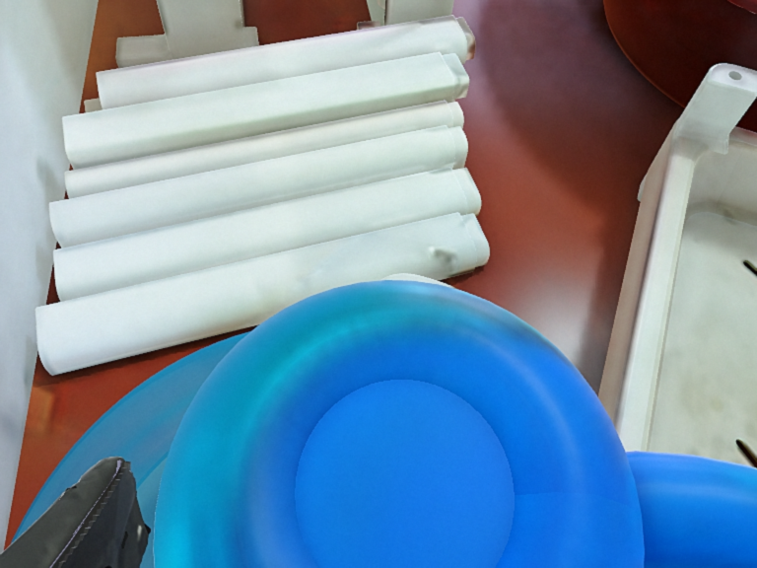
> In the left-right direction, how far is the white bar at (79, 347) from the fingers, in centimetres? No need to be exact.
Close to 14cm left.
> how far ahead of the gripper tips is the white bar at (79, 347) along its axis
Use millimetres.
Around 178mm to go.
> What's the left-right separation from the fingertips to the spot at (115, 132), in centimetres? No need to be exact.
It's 14cm left.
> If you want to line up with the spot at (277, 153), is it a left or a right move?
Going by the photo, left.
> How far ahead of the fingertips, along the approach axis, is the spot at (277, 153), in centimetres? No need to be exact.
Looks like 29cm.
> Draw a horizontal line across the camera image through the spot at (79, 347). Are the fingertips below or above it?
The fingertips appear below the spot at (79, 347) in the camera image.
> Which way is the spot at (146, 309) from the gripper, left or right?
Left!
